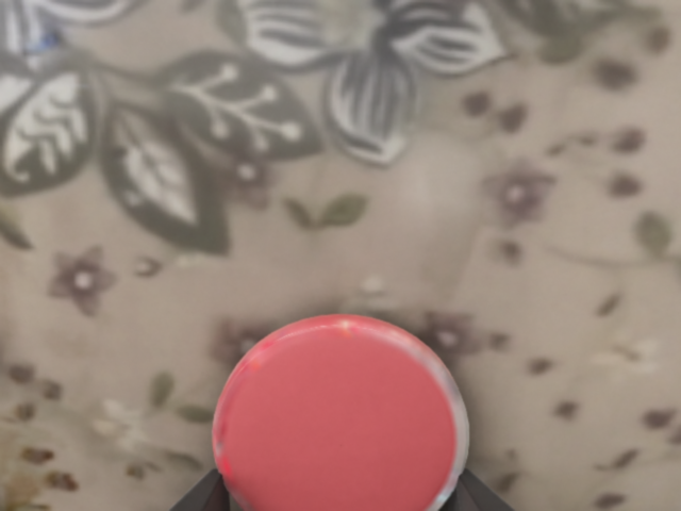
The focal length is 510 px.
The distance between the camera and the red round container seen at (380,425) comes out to 4in.
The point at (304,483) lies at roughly 4in from the camera.
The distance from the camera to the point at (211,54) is 3in.
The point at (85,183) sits 4in from the camera.
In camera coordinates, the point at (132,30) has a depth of 3in.
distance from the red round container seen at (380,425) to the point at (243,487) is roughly 1in
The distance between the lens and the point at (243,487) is 4in.
